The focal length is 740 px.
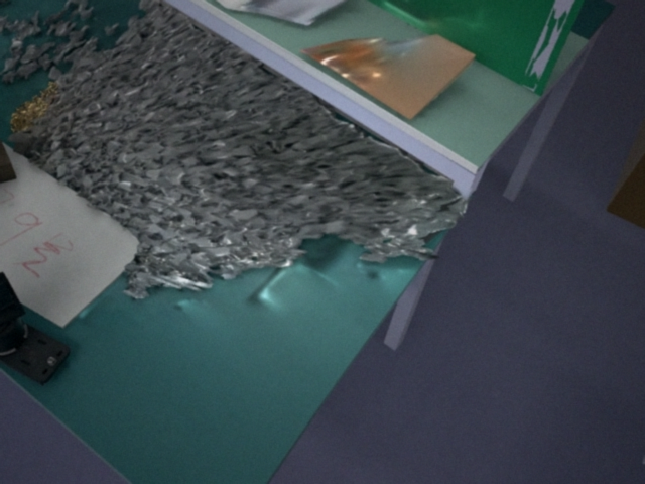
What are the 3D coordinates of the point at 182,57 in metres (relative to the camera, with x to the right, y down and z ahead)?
(-0.299, -0.394, 1.590)

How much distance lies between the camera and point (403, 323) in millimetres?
1947

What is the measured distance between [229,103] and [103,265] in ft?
1.439

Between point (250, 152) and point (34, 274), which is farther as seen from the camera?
point (250, 152)

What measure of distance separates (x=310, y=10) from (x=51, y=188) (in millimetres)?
578

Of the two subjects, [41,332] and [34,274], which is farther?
[34,274]

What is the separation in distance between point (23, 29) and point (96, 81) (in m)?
0.228

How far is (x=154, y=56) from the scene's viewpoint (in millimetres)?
1578

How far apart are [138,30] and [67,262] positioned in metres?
0.604

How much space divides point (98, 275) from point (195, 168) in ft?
0.894

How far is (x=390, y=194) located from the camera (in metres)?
1.433

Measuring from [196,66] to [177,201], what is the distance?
14.22 inches

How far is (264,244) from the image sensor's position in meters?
1.345

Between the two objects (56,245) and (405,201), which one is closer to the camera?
(56,245)

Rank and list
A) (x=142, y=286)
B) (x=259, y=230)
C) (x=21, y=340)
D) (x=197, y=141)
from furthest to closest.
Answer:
(x=197, y=141), (x=259, y=230), (x=142, y=286), (x=21, y=340)

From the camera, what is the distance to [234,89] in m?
1.550

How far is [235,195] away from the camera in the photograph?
1394 millimetres

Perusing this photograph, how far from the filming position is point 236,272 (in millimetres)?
1301

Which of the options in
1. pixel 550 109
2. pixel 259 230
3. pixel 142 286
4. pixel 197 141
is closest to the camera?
pixel 142 286

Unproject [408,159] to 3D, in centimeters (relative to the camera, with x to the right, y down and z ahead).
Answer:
(17.3, -16.5, 148.8)

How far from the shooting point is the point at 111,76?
154.3 cm

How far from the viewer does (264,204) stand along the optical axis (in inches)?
54.59

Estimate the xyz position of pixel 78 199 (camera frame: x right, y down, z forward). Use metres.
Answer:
(-0.450, -0.079, 1.366)
